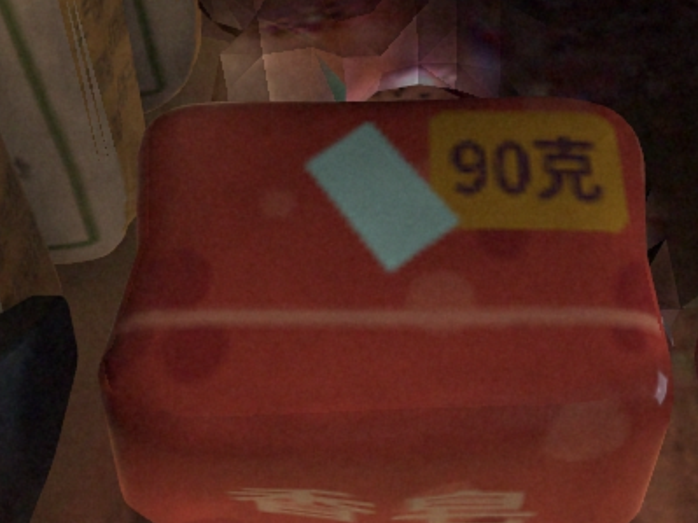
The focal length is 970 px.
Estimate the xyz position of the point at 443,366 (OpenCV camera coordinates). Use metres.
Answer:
(0.010, 0.011, 0.103)

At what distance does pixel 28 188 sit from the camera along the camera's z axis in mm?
159

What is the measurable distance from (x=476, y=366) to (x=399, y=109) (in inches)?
1.50

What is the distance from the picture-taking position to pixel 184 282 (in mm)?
110

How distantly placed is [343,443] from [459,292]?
0.02 metres

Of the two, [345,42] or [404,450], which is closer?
[404,450]

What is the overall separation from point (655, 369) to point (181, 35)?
0.384 feet

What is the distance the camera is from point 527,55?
0.17 meters

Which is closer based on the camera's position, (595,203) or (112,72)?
(595,203)

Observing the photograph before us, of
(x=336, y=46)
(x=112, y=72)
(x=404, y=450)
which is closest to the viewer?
(x=404, y=450)

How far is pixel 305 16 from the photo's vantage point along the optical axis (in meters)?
0.18

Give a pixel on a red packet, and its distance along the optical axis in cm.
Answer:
[296, 420], 10.3 cm

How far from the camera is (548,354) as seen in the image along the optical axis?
104 mm

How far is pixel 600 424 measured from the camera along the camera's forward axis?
10.3 cm

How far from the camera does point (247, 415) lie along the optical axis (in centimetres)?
10.2

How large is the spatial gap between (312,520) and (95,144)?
0.07 m

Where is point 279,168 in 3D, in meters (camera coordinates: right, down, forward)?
(-0.009, -0.011, 0.119)

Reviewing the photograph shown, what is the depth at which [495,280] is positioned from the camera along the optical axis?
10.9 centimetres
